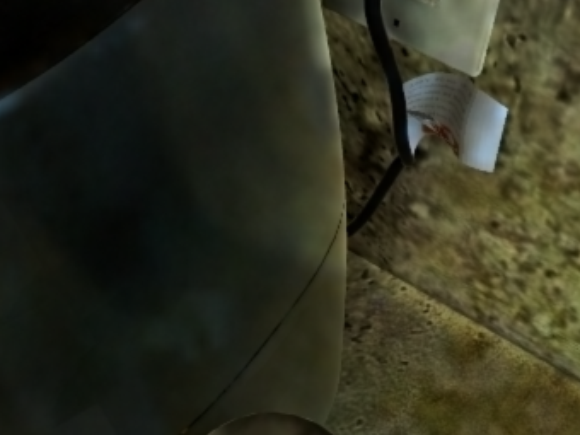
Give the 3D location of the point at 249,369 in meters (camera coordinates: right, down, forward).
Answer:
(-0.014, 0.051, 0.303)

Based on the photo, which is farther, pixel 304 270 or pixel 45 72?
pixel 304 270

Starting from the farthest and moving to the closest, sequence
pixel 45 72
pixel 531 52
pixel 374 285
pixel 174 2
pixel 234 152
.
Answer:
1. pixel 374 285
2. pixel 531 52
3. pixel 234 152
4. pixel 174 2
5. pixel 45 72

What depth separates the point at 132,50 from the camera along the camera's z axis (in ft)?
0.649

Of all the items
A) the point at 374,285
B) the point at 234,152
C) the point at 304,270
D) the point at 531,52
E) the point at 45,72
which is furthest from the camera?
the point at 374,285

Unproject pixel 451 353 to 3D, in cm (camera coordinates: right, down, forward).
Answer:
(8.8, 7.4, 49.0)

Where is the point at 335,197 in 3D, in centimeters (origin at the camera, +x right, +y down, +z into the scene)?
(1.6, -0.7, 31.7)

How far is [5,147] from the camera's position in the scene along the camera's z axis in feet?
0.604

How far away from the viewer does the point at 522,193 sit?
1.326 ft

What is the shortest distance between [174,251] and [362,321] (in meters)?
0.277

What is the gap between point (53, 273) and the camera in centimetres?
21.0

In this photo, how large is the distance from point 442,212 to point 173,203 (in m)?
0.244

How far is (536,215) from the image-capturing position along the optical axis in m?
0.409

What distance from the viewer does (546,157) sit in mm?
380

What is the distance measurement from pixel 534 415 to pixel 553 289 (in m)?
0.075

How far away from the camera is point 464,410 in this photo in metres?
0.471

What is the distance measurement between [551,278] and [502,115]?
0.132m

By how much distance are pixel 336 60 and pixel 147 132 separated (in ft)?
0.717

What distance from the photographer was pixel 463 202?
43.4 cm

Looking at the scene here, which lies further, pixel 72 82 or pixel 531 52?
pixel 531 52

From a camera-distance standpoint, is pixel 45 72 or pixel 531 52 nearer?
pixel 45 72

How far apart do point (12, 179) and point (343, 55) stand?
0.246m

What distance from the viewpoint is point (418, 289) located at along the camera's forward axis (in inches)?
20.18
